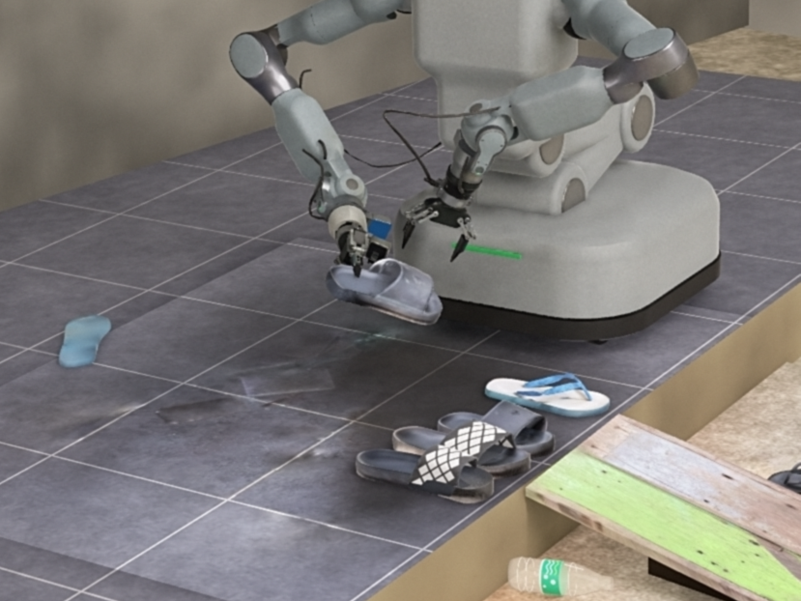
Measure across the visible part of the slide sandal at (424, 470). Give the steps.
Real size ≈ 8.4 cm
Endpoints: (420, 490), (431, 446)
Size in pixels = √((431 − 420)² + (490 − 446)²) = 45 px
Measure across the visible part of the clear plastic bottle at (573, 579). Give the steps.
Real size ≈ 18.6 cm
Endpoints: (508, 572), (613, 584)
Size in pixels = √((613 − 508)² + (584 − 572)²) = 106 px
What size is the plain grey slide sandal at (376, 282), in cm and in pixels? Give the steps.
Real size ≈ 23.2 cm
Endpoints: (329, 268), (440, 301)
Size in pixels = √((440 − 329)² + (301 − 268)²) = 116 px
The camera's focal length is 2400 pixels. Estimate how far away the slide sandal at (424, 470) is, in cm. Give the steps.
Distance = focal length × real size / size in pixels = 2400 × 8.4 / 45 = 448.0 cm
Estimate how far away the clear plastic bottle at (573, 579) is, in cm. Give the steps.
Distance = focal length × real size / size in pixels = 2400 × 18.6 / 106 = 421.1 cm
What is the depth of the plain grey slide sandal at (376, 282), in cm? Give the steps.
Distance = focal length × real size / size in pixels = 2400 × 23.2 / 116 = 480.0 cm
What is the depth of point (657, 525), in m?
4.258
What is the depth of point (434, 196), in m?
5.056
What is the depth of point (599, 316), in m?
4.801
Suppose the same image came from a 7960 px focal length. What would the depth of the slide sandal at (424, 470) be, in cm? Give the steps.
Distance = focal length × real size / size in pixels = 7960 × 8.4 / 45 = 1485.9 cm
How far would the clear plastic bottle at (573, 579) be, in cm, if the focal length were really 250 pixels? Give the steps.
Distance = focal length × real size / size in pixels = 250 × 18.6 / 106 = 43.9 cm
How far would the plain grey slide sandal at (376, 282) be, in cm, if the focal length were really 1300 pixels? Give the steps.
Distance = focal length × real size / size in pixels = 1300 × 23.2 / 116 = 260.0 cm
